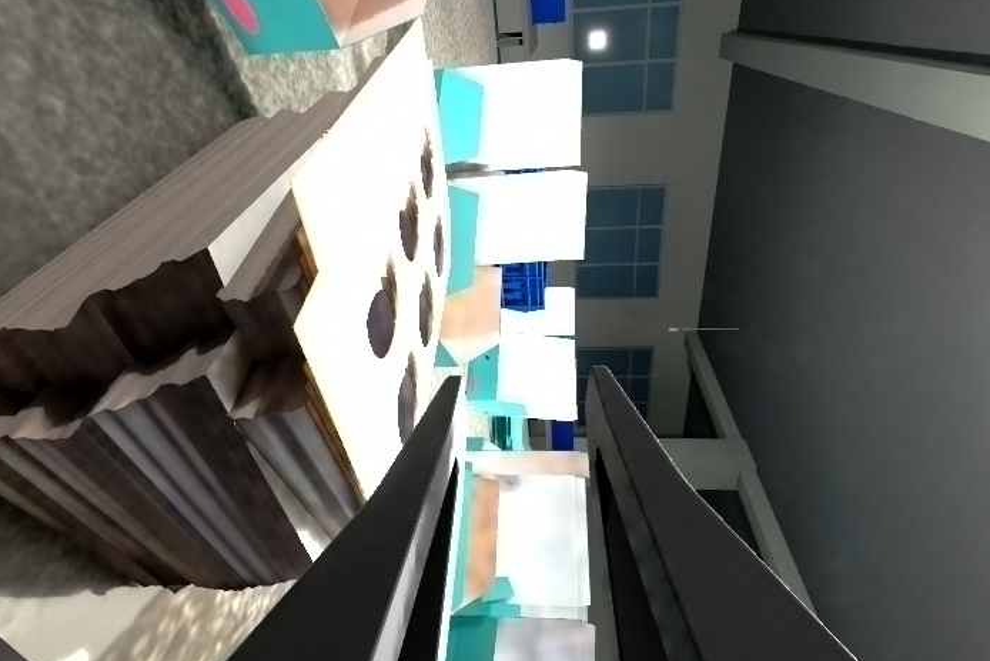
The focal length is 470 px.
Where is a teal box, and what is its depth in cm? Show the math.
Position in the image: (544, 371)
Opposite edges: (520, 416), (526, 317)
Apparent span = sqrt((526 - 520)^2 + (416 - 317)^2) = 99 px
Real span: about 21.4 cm
Depth = focal length * real span / apparent span = 470 * 21.4 / 99 = 101.6 cm
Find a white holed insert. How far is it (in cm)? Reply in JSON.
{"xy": [330, 209], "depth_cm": 12.6}
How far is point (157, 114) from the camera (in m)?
0.236
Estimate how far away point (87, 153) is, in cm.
20.1
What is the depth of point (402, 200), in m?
0.234
